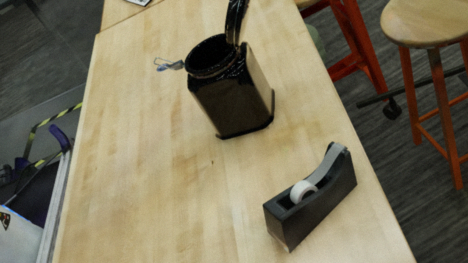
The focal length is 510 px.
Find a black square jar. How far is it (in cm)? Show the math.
Location: (243, 101)
Edge pixels: (206, 38), (271, 121)
Size in pixels = √((271 − 206)² + (121 − 38)²) = 105 px
Real size ≈ 19.3 cm
Distance from the camera = focal length × real size / size in pixels = 510 × 19.3 / 105 = 93.7 cm
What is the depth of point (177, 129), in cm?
105.7
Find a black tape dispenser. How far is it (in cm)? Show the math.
Location: (289, 223)
Edge pixels: (270, 234), (350, 154)
Size in pixels = √((350 − 270)² + (234 − 154)²) = 113 px
Real size ≈ 16.4 cm
Distance from the camera = focal length × real size / size in pixels = 510 × 16.4 / 113 = 74.0 cm
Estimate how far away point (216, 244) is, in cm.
79.9
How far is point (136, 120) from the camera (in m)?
1.15
